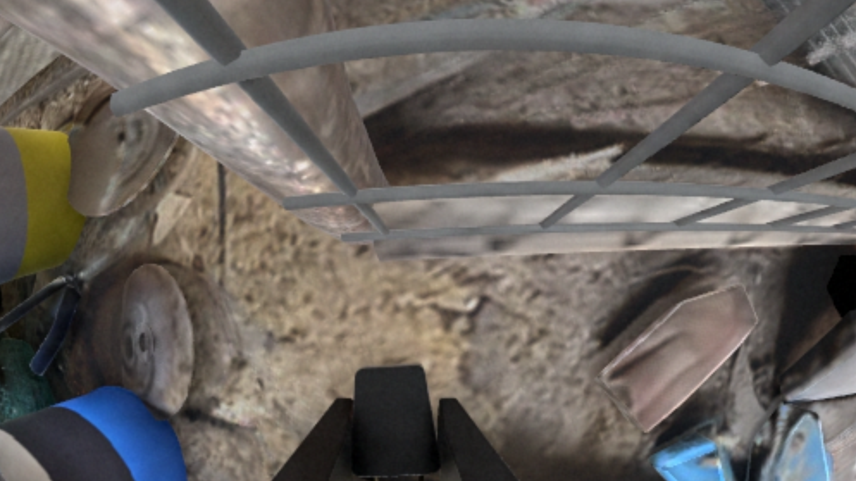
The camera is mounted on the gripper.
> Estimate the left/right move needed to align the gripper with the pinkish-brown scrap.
Right: 15.3 cm.
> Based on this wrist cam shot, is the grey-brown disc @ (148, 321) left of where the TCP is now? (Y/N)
Y.
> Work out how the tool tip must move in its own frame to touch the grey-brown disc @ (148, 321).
Left: 13.1 cm, down: 3.1 cm, forward: 8.3 cm.
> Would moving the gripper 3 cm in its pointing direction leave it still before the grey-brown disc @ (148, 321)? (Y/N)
Y.
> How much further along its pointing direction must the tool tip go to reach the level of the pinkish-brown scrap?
5.8 cm.
